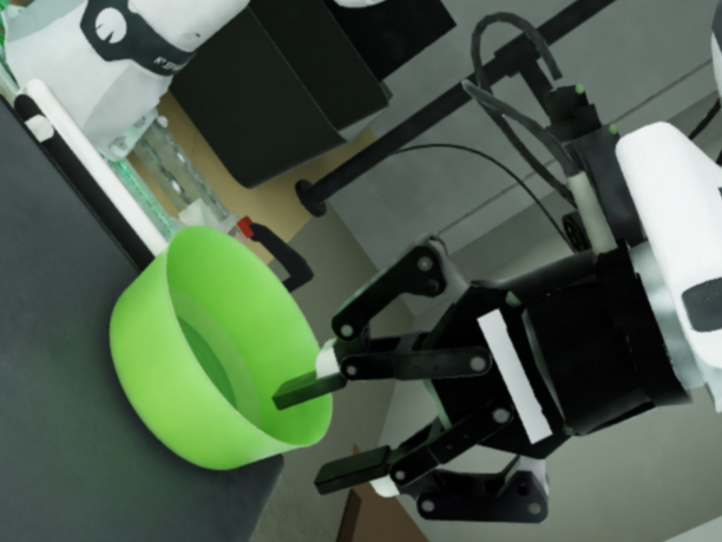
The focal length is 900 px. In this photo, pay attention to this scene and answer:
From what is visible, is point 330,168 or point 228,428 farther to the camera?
point 330,168

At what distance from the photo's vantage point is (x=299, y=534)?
2275 mm

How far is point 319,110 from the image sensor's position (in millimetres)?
1181

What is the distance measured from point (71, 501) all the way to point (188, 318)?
0.500ft

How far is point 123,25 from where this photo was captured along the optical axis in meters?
0.835

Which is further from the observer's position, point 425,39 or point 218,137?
point 425,39

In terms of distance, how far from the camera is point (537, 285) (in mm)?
378

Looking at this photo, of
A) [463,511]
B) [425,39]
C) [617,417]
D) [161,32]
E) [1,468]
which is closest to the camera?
[1,468]

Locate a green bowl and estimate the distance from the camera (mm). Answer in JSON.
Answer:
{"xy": [184, 324], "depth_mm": 469}

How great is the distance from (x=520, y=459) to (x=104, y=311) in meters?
0.203

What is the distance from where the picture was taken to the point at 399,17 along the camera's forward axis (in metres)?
1.608

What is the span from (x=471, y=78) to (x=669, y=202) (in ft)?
3.194

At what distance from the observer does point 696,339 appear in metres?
0.326

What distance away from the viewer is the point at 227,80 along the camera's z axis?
1206 mm

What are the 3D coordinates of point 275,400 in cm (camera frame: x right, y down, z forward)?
(-4.0, 6.1, 41.9)

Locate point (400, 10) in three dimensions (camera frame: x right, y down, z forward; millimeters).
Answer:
(69, -460, 1602)

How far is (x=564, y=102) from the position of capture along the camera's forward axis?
44.0 centimetres

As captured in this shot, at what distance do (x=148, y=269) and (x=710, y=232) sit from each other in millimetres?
237
